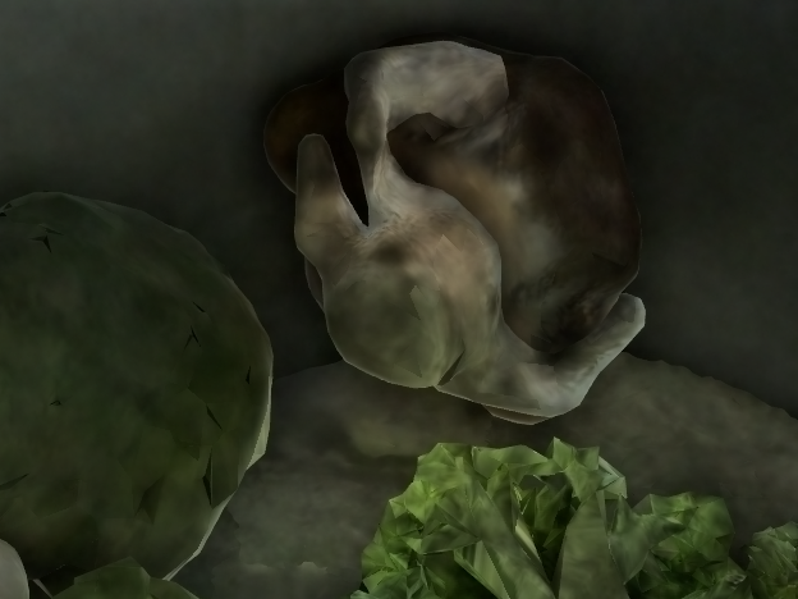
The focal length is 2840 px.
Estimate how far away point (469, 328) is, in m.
0.376
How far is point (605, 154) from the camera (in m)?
0.377
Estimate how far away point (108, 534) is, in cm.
35.8
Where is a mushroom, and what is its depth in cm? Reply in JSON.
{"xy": [422, 238], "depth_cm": 37.5}
